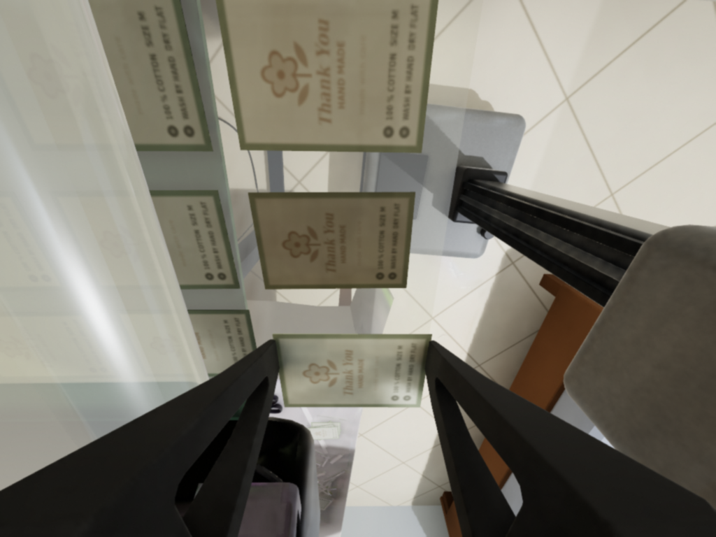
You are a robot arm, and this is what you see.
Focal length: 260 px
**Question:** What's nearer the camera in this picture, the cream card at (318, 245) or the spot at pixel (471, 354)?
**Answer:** The cream card at (318, 245)

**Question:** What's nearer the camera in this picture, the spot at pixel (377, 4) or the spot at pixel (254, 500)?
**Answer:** The spot at pixel (377, 4)

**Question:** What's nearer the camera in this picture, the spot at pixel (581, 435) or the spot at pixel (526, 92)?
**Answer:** The spot at pixel (581, 435)

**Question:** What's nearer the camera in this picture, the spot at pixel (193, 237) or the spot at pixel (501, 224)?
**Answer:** The spot at pixel (193, 237)

